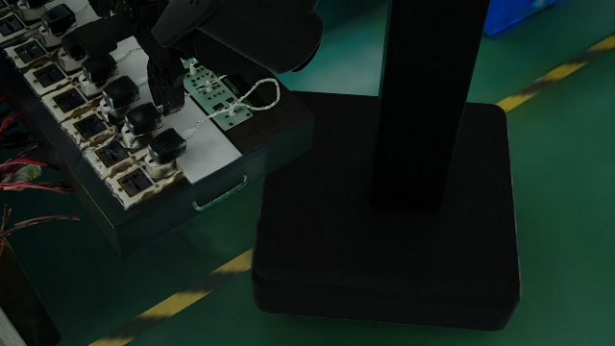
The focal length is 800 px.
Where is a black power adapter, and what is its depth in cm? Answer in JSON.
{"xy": [145, 124], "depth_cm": 123.8}
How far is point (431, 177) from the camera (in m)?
1.722
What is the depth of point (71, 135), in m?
1.280
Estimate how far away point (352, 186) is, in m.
1.867
